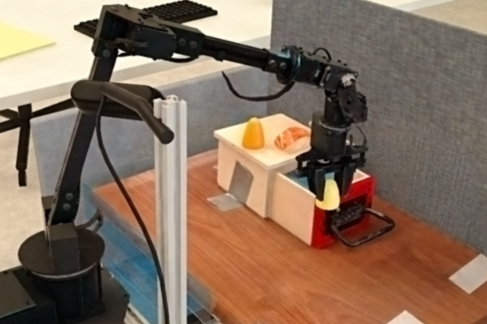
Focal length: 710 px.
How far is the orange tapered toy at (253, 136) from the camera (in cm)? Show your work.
Physical size ≈ 4.9 cm
Endpoints: (253, 117), (253, 149)
Apparent size = 149 − 117 = 32 px
Depth = focal length × physical size ÷ apparent size = 710 × 4.9 ÷ 32 = 108.7 cm
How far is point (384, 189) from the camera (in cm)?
117.9
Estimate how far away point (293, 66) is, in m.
0.84
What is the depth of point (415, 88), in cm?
107.2
